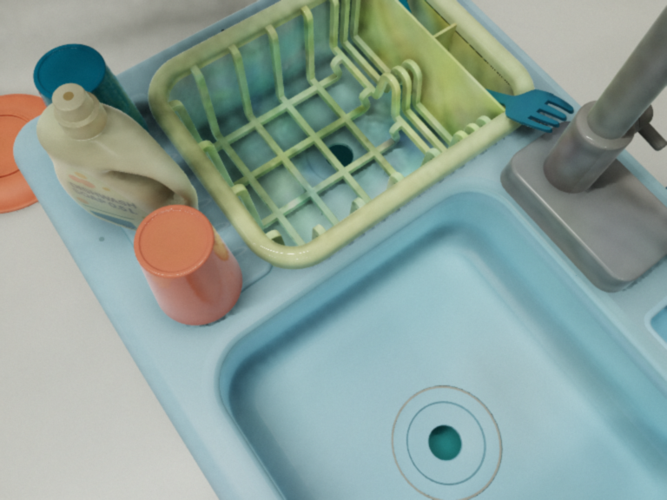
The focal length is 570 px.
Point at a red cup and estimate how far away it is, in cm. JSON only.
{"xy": [181, 280], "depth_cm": 21.9}
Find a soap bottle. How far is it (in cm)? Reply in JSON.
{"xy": [106, 172], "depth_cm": 22.4}
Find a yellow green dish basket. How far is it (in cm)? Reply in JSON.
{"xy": [458, 74], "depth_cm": 32.0}
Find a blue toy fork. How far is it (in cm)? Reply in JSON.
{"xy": [518, 108], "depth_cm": 30.1}
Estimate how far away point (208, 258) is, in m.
0.22
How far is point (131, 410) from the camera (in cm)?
34.5
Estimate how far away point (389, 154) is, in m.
0.37
